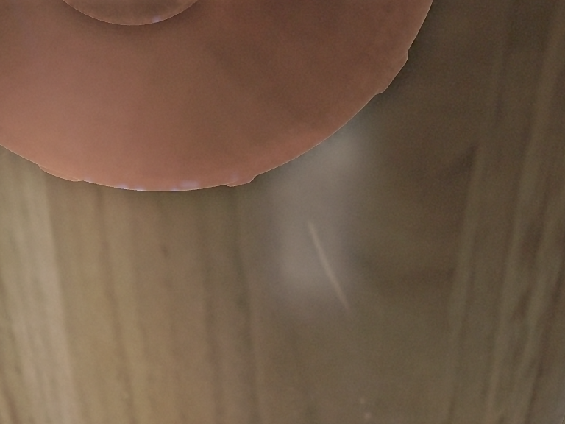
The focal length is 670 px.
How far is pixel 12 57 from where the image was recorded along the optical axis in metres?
0.093

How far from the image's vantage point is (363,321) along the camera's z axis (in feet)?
0.453

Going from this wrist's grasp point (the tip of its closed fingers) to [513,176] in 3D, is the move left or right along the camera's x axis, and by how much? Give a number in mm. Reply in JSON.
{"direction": "right", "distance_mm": 45}

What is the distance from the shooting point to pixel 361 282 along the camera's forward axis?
0.134m

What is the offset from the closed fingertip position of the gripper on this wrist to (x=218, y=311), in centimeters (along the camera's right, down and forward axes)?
(-1.0, 1.5, 4.8)

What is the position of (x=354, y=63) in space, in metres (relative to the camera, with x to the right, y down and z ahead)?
(0.010, -0.021, 0.095)

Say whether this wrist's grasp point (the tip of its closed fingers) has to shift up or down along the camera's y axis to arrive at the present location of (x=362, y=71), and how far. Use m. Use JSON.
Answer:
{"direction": "up", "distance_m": 0.025}

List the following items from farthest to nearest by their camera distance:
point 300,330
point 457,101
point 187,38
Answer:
point 300,330 > point 457,101 > point 187,38

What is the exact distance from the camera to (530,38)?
0.367 feet

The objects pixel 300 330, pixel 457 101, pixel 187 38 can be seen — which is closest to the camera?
pixel 187 38

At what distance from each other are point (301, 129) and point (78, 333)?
0.229ft

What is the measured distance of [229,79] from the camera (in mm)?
96

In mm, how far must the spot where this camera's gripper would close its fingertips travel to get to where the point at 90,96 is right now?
34

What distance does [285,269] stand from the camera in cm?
13.2

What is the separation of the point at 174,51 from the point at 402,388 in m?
0.090

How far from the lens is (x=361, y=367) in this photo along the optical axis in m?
0.144

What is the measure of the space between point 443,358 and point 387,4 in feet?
0.265

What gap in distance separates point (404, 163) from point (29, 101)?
0.064m

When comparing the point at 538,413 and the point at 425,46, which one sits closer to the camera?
the point at 425,46

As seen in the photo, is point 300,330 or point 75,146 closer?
point 75,146

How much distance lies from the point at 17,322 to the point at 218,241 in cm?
4.6

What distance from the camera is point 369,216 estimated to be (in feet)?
0.416

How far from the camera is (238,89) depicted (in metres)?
0.096

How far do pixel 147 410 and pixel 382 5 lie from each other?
0.332 ft

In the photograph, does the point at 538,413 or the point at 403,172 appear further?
the point at 538,413

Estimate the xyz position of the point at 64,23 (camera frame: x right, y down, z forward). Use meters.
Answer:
(-0.030, -0.026, 0.091)

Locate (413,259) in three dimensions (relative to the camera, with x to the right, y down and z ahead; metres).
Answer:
(0.025, 0.009, 0.131)
